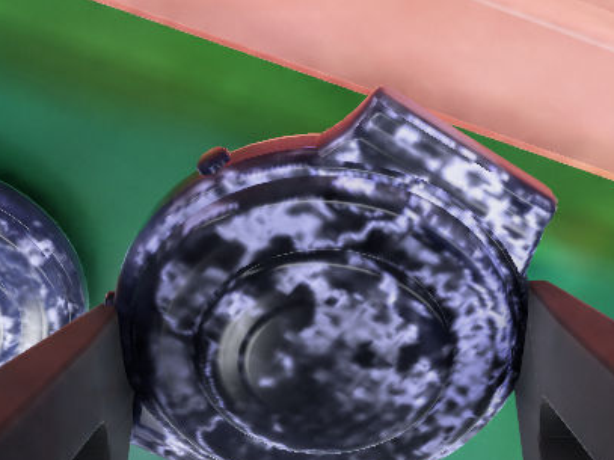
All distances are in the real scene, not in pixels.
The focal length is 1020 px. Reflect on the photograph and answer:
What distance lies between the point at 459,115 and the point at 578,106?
15 millimetres

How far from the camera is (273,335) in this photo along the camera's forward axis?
4.31 inches

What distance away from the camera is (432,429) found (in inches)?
4.66

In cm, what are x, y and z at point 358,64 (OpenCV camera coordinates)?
(0.6, -2.1, 12.6)

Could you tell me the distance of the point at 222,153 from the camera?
0.347 ft

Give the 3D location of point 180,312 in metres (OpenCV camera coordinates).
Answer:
(-0.014, 0.009, 0.110)

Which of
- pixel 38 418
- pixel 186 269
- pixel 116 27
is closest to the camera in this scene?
pixel 38 418

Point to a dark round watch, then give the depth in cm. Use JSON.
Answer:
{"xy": [291, 341], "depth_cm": 11.0}

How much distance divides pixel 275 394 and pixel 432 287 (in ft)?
0.071

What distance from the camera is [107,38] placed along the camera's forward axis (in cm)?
15.1

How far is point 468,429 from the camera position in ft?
0.391

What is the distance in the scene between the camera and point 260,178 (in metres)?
0.104

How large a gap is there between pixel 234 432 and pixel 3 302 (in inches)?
2.31

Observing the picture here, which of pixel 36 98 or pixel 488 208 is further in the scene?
pixel 36 98

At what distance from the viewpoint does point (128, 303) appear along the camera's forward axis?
112 mm

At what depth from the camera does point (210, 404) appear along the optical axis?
0.117 metres

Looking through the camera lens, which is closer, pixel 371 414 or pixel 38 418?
pixel 38 418

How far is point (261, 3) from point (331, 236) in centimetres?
3.4
